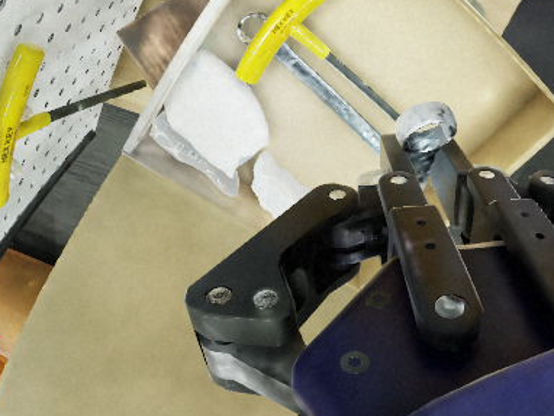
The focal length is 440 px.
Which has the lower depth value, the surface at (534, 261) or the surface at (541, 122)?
surface at (534, 261)

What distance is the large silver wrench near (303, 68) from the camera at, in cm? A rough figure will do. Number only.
31

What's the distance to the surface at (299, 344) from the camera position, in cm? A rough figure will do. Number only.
9

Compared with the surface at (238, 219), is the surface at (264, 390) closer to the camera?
yes

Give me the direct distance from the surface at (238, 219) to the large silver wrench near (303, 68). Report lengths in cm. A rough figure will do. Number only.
13

